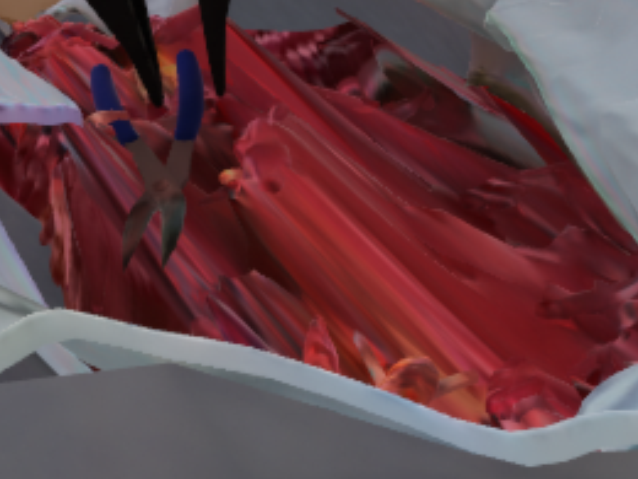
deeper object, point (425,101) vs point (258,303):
Point (425,101).
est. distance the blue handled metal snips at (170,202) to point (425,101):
9 inches.
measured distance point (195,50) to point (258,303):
6 inches.
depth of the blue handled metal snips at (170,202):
24 inches.
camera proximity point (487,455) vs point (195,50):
Point (487,455).
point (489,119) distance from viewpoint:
31 inches.
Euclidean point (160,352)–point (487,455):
3 inches.
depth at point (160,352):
12 inches.
